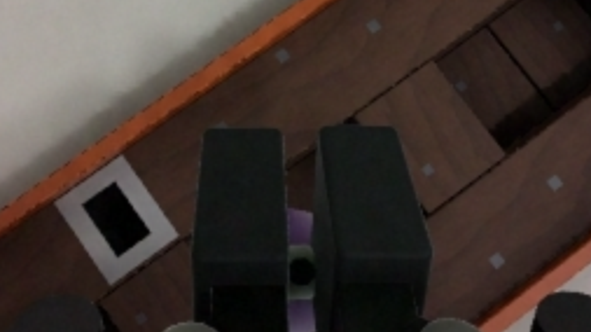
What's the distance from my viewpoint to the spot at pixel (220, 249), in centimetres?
6.7 centimetres

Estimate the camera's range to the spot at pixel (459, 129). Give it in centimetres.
14.9 centimetres

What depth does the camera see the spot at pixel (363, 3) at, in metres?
0.150 metres

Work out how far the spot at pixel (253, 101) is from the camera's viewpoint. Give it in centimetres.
14.7 centimetres

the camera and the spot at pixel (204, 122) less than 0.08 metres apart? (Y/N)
N

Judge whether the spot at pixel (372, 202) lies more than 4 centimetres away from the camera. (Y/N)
Y

